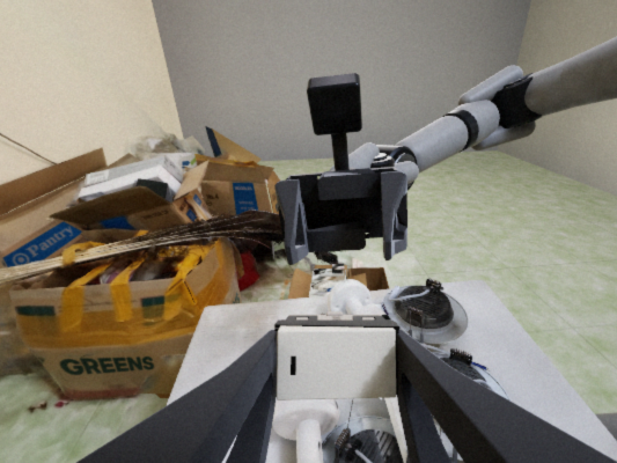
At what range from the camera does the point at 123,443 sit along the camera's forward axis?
0.05 meters

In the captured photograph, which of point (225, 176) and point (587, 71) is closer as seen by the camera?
point (587, 71)

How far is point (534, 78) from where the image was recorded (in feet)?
1.45

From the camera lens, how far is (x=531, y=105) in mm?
448

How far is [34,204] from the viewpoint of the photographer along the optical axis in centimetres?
127.4

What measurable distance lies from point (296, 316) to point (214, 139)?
5.503 feet

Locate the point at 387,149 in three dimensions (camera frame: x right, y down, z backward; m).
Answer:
(0.103, -0.105, -0.388)

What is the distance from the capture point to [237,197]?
56.72 inches

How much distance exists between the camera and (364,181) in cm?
24.8

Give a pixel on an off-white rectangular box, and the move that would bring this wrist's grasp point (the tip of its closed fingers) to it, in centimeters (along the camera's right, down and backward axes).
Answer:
(355, 355), offset (0.5, 0.0, 1.3)

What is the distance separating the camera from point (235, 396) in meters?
0.07

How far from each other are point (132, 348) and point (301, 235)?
2.639ft

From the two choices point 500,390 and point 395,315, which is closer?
point 500,390

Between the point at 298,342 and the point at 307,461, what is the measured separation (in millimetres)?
230

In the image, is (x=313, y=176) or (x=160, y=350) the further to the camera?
(x=160, y=350)

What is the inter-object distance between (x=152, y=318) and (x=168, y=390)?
0.27m

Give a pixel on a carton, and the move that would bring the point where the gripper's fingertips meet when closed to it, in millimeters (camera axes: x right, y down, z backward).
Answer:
(153, 198), offset (-511, -150, -924)

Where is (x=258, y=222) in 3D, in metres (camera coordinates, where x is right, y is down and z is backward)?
(-0.167, -0.031, -1.073)

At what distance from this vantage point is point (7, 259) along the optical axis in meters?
0.93
